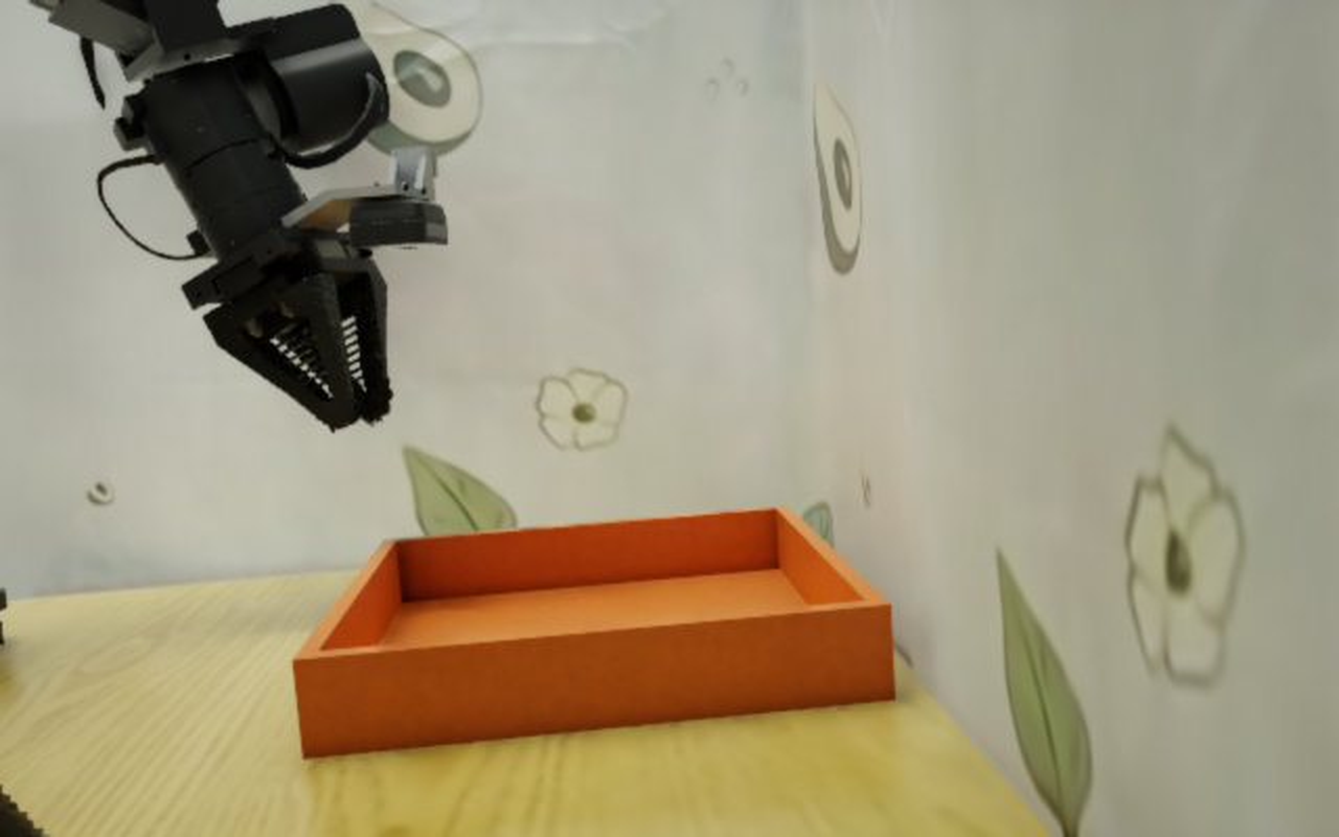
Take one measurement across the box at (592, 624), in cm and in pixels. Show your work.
True span ~ 22.8 cm
Endpoints: (297, 654), (880, 596)
Span in pixels = sqrt((880 - 297)**2 + (654 - 596)**2) = 586 px
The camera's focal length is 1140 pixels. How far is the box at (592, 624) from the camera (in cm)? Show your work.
Distance = focal length * true span / span in pixels = 1140 * 22.8 / 586 = 44.4 cm
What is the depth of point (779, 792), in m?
0.376
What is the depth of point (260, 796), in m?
0.401
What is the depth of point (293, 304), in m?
0.580
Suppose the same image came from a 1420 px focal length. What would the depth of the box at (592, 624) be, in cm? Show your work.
Distance = focal length * true span / span in pixels = 1420 * 22.8 / 586 = 55.2 cm
